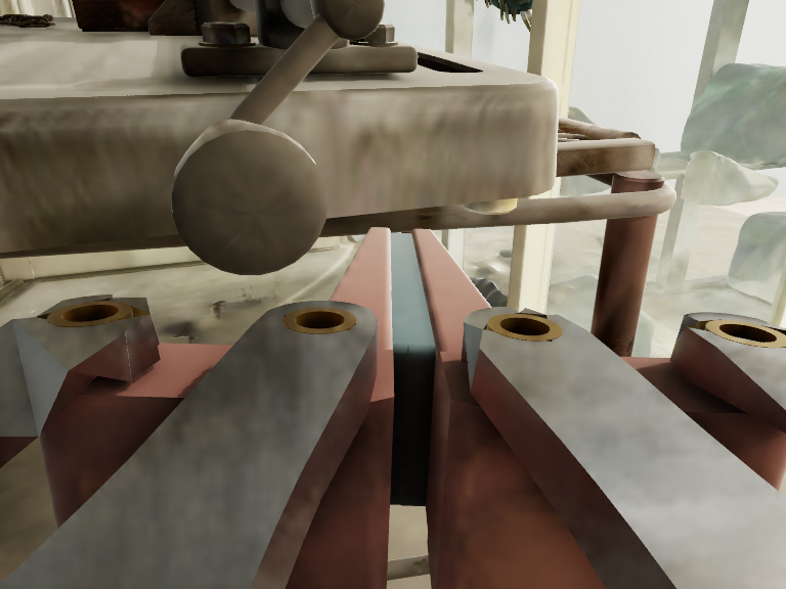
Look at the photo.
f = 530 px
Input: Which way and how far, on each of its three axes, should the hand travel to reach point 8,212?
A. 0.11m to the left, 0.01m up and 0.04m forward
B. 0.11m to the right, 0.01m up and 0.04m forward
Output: A
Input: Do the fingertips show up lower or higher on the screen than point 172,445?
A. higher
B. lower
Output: A
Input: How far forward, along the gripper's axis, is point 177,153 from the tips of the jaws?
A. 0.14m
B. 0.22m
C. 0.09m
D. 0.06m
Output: D
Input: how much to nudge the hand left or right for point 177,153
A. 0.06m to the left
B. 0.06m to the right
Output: A
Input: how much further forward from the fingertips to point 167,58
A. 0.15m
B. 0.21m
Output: A
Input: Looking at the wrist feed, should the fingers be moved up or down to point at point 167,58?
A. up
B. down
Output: A
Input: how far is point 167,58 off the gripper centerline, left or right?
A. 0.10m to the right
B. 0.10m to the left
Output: B
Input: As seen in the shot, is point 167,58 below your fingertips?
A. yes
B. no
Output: B
